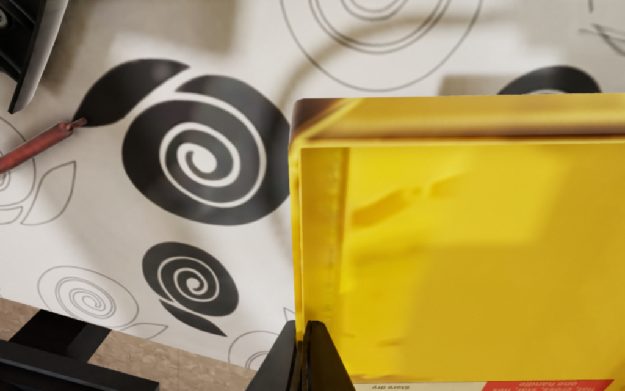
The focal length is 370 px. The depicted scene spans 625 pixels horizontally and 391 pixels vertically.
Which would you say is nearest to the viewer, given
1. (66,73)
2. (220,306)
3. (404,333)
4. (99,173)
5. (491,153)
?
(491,153)

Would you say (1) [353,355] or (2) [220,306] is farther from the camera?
(2) [220,306]

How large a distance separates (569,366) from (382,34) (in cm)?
11.7

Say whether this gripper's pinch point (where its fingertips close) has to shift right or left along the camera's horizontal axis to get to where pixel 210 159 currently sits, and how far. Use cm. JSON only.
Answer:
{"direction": "left", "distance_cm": 3.9}

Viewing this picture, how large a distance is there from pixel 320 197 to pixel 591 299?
7.4 centimetres

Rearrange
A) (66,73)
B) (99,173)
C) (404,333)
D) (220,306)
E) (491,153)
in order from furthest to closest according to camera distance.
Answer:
(220,306)
(99,173)
(66,73)
(404,333)
(491,153)

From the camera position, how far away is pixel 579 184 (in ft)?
0.228

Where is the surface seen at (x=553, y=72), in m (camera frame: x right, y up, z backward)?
(0.076, 0.039, -0.116)

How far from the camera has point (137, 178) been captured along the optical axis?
0.529 feet

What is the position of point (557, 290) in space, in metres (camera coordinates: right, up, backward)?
(0.059, -0.023, -0.089)

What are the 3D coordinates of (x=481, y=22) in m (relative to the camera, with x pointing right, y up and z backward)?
(0.052, 0.053, -0.112)

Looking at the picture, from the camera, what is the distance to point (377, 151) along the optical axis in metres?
0.065

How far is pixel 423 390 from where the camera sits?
119 millimetres

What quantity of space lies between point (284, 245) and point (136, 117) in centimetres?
8.1

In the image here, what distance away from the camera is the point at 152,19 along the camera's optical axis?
4.99 inches

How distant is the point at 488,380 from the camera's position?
116mm

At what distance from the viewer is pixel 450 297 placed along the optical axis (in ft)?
0.295

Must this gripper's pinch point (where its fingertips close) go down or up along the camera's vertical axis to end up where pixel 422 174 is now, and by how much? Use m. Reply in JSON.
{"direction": "up", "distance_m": 0.041}

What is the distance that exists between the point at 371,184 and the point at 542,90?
8.7cm

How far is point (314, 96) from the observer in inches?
5.17

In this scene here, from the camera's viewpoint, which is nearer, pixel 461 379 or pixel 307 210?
pixel 307 210

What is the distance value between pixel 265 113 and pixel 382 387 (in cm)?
10.2

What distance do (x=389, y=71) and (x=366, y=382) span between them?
101mm

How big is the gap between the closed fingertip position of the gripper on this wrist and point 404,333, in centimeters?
2.9

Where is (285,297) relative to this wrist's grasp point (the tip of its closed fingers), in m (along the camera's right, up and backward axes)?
(-0.011, -0.014, -0.091)

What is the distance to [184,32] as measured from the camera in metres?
0.127
